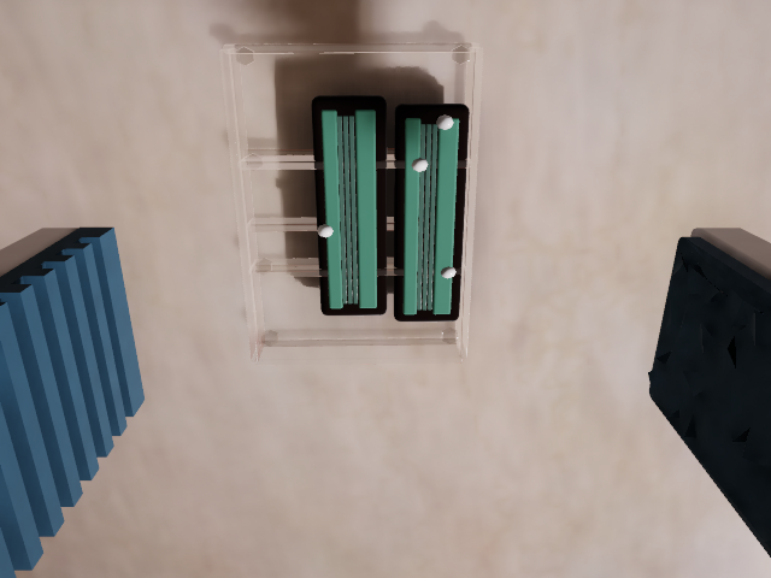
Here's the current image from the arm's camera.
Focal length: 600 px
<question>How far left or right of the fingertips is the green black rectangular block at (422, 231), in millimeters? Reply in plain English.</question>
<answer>About 6 millimetres right.</answer>
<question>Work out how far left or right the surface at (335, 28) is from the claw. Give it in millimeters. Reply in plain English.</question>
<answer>9 millimetres left.</answer>
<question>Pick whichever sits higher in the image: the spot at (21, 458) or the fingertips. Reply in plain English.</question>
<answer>The fingertips are higher in the image.</answer>
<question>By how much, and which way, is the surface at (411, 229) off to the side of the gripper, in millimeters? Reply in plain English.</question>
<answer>4 millimetres right, roughly.</answer>
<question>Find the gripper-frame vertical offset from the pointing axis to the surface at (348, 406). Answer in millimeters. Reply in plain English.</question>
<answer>You'd move 41 millimetres down.</answer>
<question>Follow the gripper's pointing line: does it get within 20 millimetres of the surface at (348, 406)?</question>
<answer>No</answer>
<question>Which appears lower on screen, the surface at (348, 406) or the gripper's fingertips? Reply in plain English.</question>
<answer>The surface at (348, 406) is lower in the camera image.</answer>
